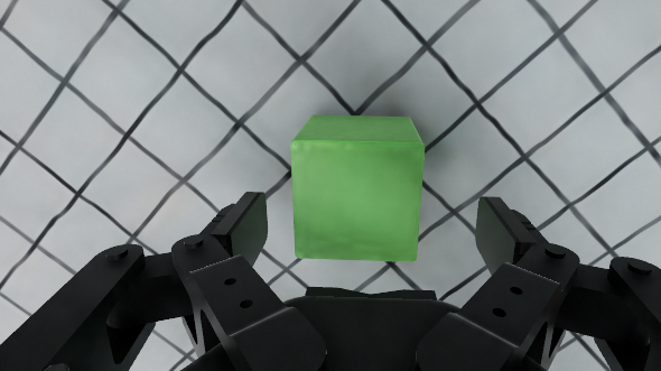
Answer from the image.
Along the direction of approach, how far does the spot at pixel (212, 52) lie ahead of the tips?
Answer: The forward offset of the spot at pixel (212, 52) from the gripper's fingertips along the gripper's axis is 1.6 in.
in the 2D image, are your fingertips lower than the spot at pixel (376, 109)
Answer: Yes.
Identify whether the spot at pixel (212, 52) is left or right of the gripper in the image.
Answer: The lateral correction needed for the spot at pixel (212, 52) is to the left.
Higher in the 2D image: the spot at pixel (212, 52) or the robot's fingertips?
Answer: In the 2D image, the spot at pixel (212, 52) appears higher than the robot's fingertips.
